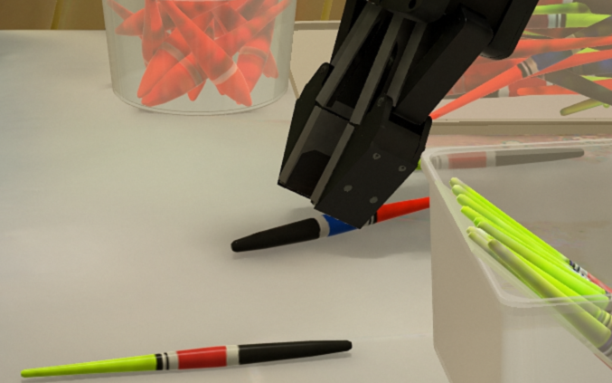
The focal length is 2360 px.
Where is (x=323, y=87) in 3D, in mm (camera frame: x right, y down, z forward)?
(7, -45, 1026)

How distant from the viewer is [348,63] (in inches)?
40.02

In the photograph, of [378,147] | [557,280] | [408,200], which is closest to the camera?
[557,280]

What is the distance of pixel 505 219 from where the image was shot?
32.92 inches

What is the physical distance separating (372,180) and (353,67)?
0.178ft

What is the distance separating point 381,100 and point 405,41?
0.098ft

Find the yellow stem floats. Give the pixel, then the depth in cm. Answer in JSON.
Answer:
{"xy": [501, 253], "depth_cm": 77.4}

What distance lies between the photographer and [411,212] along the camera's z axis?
1.05m

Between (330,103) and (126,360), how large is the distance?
7.47 inches

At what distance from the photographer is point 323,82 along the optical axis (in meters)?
1.03

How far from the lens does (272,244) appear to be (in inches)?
39.58

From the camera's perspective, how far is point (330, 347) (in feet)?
2.94

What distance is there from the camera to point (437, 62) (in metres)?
0.98

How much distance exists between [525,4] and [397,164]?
0.09 m

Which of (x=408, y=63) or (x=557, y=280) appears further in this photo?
(x=408, y=63)

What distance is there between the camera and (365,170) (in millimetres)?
991

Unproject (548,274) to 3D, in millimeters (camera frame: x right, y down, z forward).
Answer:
(82, 28, 800)

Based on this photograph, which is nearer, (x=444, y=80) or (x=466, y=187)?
(x=466, y=187)
